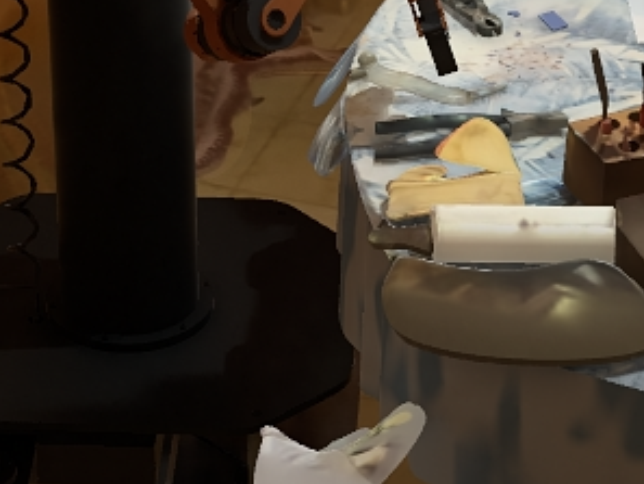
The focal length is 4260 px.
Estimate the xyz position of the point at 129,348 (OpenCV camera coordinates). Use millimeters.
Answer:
(-216, 119, 4759)

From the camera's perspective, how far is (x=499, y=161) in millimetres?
4383

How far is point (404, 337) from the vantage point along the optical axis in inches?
163.57

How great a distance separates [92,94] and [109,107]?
0.02 meters

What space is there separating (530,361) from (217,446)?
789mm

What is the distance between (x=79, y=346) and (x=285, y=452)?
2.044 feet

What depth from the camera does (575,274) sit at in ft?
13.88

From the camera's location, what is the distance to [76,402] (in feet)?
15.36

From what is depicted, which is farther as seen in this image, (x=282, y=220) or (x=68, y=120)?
(x=282, y=220)

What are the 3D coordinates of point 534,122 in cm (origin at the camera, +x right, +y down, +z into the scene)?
(22.3, -12.5, 449.0)

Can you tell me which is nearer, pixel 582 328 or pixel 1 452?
pixel 582 328

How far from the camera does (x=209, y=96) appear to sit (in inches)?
235.74

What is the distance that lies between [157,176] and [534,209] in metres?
0.55

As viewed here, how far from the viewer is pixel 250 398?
4.69 meters

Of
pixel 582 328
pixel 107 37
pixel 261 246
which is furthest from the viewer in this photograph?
pixel 261 246

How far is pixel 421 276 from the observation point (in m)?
4.22

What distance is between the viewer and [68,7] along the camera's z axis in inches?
179.61
